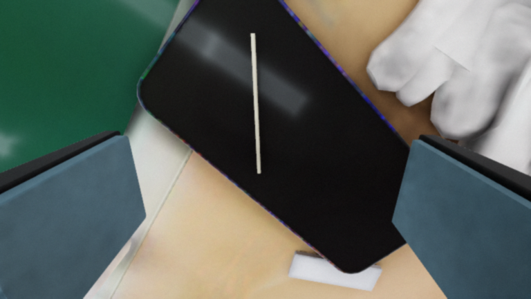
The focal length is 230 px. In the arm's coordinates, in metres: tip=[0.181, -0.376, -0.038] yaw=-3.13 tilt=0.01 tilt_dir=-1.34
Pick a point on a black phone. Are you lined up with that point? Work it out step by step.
Black phone: at (343, 216)
Going straight down, the gripper lands at: (269, 137)
Error right in the image ≈ 0.040 m
Error up in the image ≈ -0.044 m
Image right, in the arm's axes = (cos(yaw), sin(yaw)) = (cos(-3.13), sin(-3.13)) = (-1.000, -0.012)
Image up, in the arm's axes = (-sin(yaw), cos(yaw)) = (0.012, -1.000)
Move = error right · image right + error up · image up = 0.040 · (-1.000, -0.012) + (-0.044) · (0.012, -1.000) = (-0.041, 0.044) m
New position = tip + move = (0.181, -0.376) + (-0.041, 0.044) = (0.140, -0.332) m
Length of the move = √((-0.041)² + 0.044²) = 0.060 m
Lined up (within 0.02 m)? 0.060 ≥ 0.02, so no
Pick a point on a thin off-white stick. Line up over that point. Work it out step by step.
Thin off-white stick: at (254, 54)
Going straight down, the gripper lands at: (269, 137)
Error right in the image ≈ -0.007 m
Error up in the image ≈ 0.036 m
Image right, in the arm's axes = (cos(yaw), sin(yaw)) = (cos(-3.13), sin(-3.13)) = (-1.000, -0.012)
Image up, in the arm's axes = (-sin(yaw), cos(yaw)) = (0.012, -1.000)
Move = error right · image right + error up · image up = -0.007 · (-1.000, -0.012) + 0.036 · (0.012, -1.000) = (0.007, -0.036) m
New position = tip + move = (0.181, -0.376) + (0.007, -0.036) = (0.188, -0.412) m
Length of the move = √(0.007² + (-0.036)²) = 0.037 m
Lined up before the move (within 0.02 m)? 0.037 ≥ 0.02, so no
